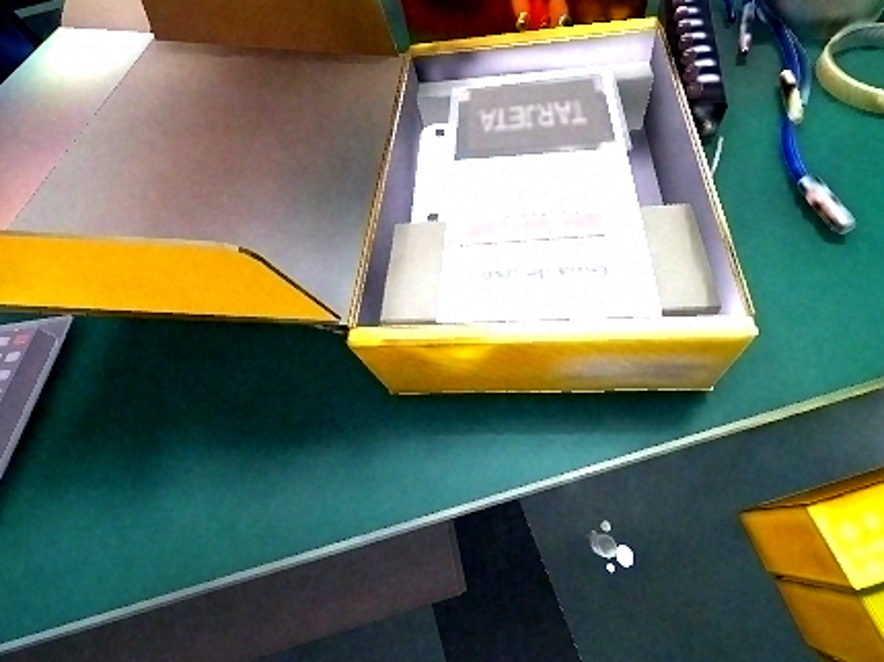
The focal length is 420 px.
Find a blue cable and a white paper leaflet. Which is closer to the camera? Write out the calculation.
Blue cable: pixel (800, 72), depth ~ 31.4 cm
White paper leaflet: pixel (586, 284), depth ~ 19.5 cm
Comparison: 19.5 < 31.4
Closer to the camera: white paper leaflet
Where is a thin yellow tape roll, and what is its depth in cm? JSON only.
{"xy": [835, 81], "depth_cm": 29.7}
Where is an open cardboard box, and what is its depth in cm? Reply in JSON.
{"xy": [101, 171], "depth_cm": 21.4}
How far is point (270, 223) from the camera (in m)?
0.203
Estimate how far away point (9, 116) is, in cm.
23.1
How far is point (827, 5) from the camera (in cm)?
31.5
